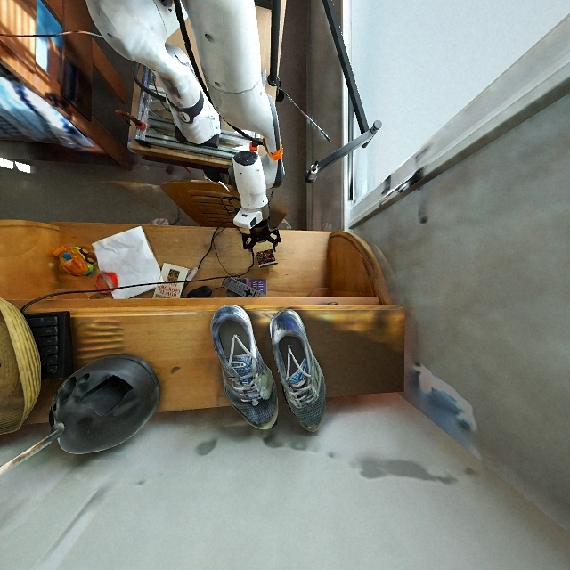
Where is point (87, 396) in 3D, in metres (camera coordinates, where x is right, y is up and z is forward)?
(-0.352, -0.200, 0.310)

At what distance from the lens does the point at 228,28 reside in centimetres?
25.6

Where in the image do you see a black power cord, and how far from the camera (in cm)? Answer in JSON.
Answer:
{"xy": [194, 270], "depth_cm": 77.0}

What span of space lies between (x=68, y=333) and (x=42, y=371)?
0.258 ft

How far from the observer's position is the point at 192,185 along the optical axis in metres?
0.765

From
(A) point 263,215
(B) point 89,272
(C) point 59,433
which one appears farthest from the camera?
(B) point 89,272

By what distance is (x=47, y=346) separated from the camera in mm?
342

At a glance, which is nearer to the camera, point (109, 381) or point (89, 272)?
point (109, 381)

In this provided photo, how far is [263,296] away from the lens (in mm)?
735

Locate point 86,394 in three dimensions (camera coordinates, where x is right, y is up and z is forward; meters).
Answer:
(-0.353, -0.196, 0.310)

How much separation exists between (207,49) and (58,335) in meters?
0.583

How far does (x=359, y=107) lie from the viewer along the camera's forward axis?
1.723 feet

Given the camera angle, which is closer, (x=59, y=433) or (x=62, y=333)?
(x=59, y=433)

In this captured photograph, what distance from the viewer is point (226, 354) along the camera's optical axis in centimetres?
38.0

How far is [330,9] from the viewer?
1.689 feet

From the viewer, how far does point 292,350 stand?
397 millimetres

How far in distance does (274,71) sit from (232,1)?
2.566 feet

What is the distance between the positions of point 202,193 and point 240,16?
643 mm

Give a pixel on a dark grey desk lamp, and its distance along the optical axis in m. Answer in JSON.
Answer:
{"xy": [105, 392], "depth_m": 0.332}

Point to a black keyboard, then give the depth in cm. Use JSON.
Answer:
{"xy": [54, 328], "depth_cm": 34.4}
